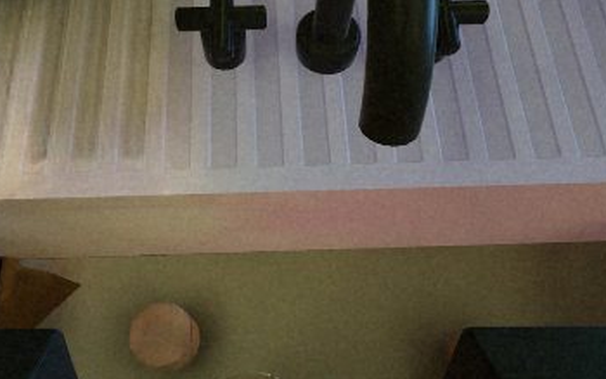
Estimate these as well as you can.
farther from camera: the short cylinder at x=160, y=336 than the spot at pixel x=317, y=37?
yes
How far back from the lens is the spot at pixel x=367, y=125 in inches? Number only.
4
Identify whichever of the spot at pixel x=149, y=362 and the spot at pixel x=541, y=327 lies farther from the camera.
spot at pixel x=149, y=362
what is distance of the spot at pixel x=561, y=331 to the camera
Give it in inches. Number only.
2
